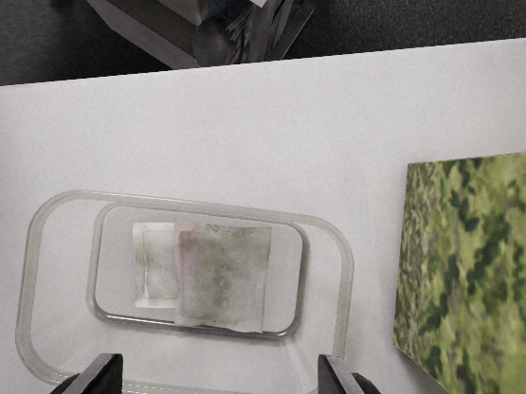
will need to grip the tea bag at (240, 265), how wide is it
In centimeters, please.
6.0 cm
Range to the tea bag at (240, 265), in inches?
7.3 in
